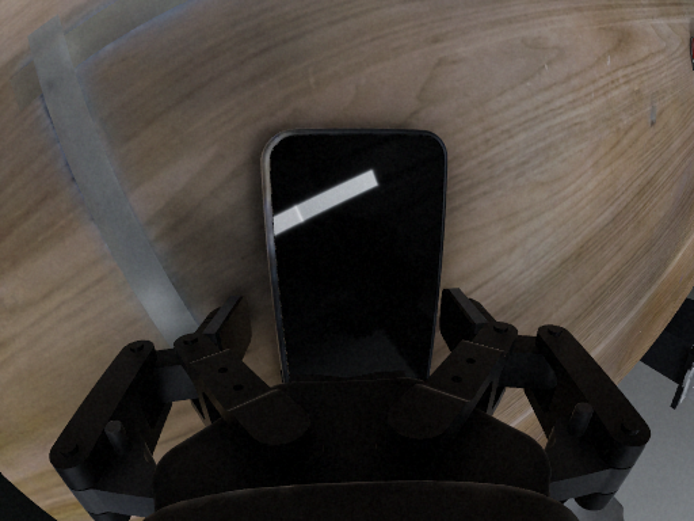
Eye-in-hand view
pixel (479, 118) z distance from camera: 15.7 cm
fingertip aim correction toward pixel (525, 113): Right: 10.2 cm and up: 9.7 cm
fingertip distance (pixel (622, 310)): 29.3 cm
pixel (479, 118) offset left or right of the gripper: Right: 6.9 cm
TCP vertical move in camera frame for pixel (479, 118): Up
